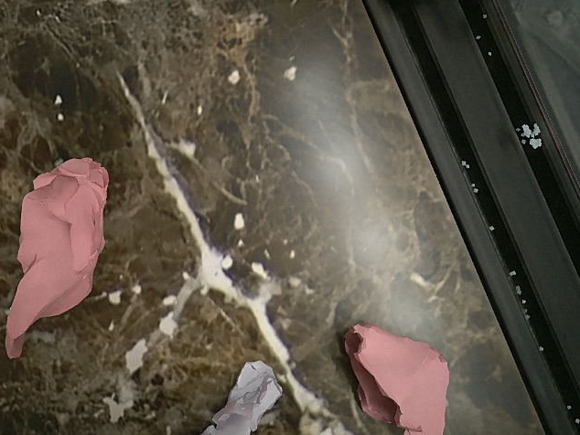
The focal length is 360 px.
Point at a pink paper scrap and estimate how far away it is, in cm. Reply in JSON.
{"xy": [390, 363], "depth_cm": 14.5}
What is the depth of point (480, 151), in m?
0.17
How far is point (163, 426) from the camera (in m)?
0.16
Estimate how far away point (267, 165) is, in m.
0.17
